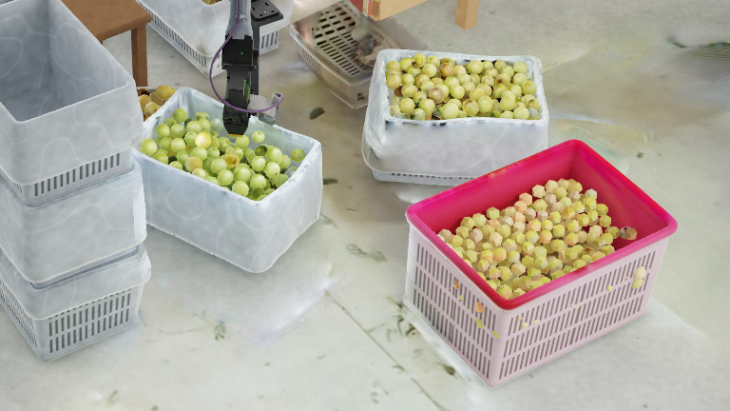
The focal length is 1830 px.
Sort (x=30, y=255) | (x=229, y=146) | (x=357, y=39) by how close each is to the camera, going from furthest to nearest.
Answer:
1. (x=357, y=39)
2. (x=229, y=146)
3. (x=30, y=255)

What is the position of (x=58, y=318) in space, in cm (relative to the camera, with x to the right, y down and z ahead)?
(-69.5, 25.5, 415.6)

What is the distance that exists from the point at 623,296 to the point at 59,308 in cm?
131.5

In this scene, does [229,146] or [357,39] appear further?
[357,39]

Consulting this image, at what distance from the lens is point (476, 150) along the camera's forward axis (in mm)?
4668

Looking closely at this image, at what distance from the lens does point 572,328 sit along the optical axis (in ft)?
14.070

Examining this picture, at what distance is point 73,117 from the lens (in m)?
3.820

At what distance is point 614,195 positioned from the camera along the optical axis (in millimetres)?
4407

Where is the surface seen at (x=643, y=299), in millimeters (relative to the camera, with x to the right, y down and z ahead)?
(671, 225, 4406)

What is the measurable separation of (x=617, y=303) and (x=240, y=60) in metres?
1.060

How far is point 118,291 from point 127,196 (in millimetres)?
261

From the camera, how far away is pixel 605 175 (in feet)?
14.489

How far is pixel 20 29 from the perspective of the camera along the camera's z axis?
4118 mm

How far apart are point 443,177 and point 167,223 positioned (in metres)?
0.741

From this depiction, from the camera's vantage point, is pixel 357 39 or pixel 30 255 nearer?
pixel 30 255

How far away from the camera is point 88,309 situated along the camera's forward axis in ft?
13.764

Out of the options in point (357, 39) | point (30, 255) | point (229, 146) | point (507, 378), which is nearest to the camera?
point (30, 255)

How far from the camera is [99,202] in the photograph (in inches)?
157.42

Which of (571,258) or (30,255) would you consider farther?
(571,258)

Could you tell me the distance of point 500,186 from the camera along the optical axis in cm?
438.6

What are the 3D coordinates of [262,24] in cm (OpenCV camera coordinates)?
(-25.9, -45.9, 464.6)

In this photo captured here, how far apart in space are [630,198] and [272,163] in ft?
2.849

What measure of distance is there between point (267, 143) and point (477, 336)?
781mm
